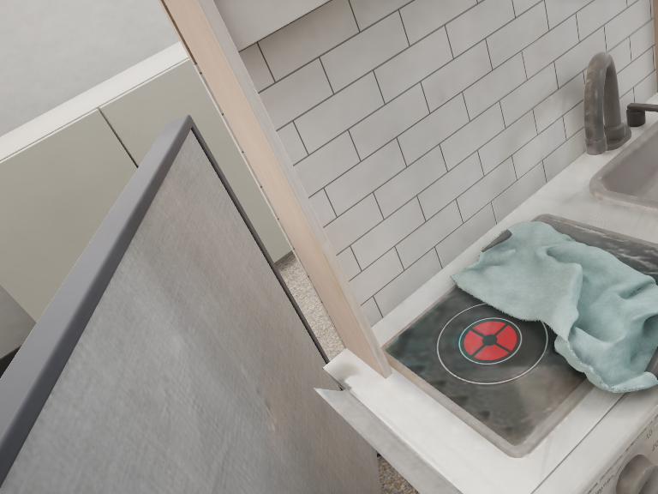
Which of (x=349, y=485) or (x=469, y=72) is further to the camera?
(x=349, y=485)

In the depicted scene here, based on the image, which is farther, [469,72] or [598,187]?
[598,187]

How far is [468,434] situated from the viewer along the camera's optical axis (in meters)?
0.439

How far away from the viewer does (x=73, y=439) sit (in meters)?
0.313

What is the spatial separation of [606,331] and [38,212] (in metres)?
1.317

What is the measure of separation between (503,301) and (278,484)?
0.309 meters

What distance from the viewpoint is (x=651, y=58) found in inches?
28.27

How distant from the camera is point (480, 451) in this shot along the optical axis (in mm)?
423

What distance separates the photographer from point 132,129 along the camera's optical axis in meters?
1.377

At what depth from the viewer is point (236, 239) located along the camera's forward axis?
27.39 inches

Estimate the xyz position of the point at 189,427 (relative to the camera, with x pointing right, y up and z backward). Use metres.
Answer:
(-0.117, -0.151, -0.437)

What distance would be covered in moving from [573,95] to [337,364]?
0.444 m

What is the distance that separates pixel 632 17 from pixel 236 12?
565 mm

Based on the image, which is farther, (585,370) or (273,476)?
(273,476)

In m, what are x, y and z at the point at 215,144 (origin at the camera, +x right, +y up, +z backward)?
(-0.328, 0.296, -1.505)

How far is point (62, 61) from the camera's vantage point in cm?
165.7

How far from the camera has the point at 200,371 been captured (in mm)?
484
